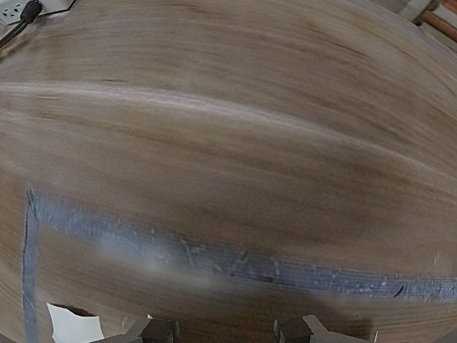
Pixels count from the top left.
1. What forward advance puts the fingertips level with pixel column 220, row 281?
It's 6.0 centimetres.
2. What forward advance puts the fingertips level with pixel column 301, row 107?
It's 5.7 centimetres.
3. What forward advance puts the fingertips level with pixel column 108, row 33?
It's 5.7 centimetres.
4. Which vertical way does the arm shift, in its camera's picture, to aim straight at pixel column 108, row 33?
Looks like up.
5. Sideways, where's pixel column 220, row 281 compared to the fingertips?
About 0.5 centimetres left.
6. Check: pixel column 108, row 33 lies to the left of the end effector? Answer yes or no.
yes
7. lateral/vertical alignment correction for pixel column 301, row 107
Roughly 4.9 centimetres right and 11.6 centimetres up.
